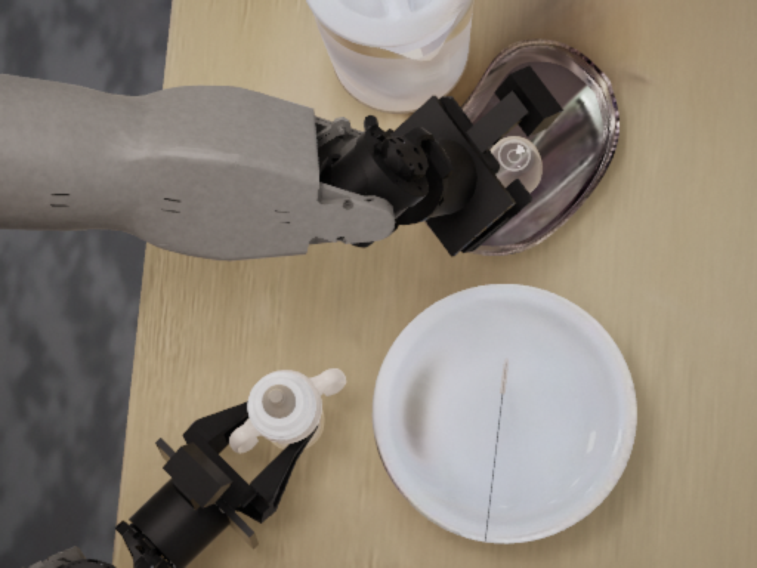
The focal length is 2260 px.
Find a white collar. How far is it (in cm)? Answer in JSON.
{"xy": [258, 416], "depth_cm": 168.0}
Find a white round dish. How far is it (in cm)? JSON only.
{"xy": [578, 429], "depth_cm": 177.0}
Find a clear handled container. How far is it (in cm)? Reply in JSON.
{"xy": [244, 444], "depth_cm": 174.5}
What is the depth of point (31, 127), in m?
1.493
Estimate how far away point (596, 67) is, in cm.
181.2
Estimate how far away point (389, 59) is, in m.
1.671
